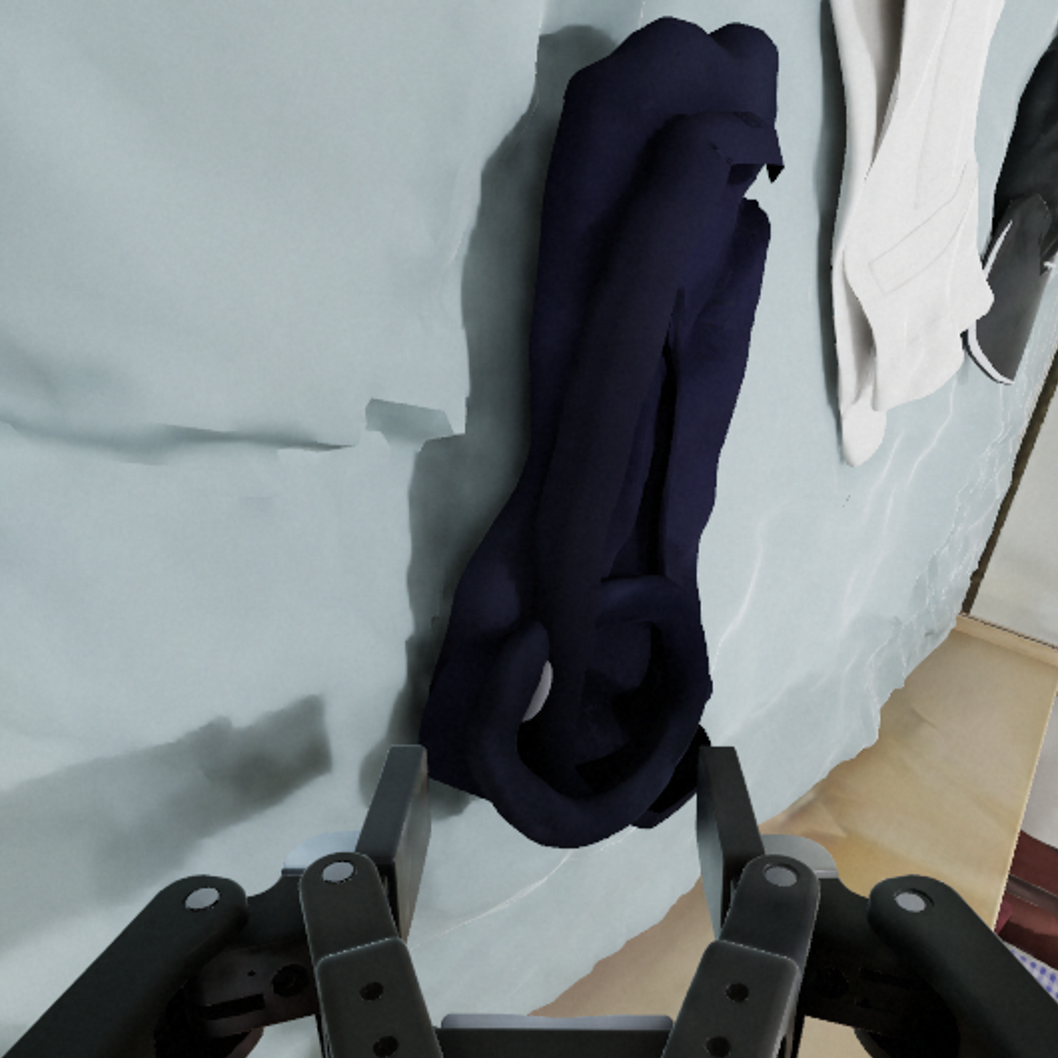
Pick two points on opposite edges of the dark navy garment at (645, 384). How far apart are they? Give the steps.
True size ≈ 20.9 cm
Edges: (541, 845), (728, 24)
Size in the image = sqrt((728 - 541)^2 + (845 - 24)^2) = 842 px
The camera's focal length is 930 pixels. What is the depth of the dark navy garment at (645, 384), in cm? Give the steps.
Distance from the camera = focal length * true size / size in the image = 930 * 20.9 / 842 = 23.1 cm
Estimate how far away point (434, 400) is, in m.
0.216
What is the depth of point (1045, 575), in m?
1.791
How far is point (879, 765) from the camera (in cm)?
78.0
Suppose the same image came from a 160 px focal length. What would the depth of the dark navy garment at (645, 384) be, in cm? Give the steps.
Distance from the camera = focal length * true size / size in the image = 160 * 20.9 / 842 = 4.0 cm
